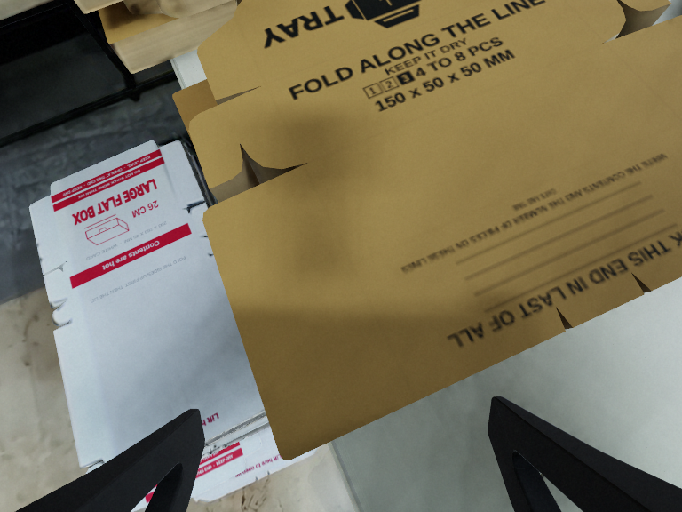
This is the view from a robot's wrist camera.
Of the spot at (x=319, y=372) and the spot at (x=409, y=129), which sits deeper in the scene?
spot at (x=409, y=129)
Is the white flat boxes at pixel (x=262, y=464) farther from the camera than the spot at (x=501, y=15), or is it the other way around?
white flat boxes at pixel (x=262, y=464)
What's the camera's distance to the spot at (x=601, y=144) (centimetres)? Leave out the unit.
14.9
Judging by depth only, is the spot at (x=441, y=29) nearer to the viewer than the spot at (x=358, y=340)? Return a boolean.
False
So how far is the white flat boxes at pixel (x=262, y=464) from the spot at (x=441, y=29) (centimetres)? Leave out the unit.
96.4
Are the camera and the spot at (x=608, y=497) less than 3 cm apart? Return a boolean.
False
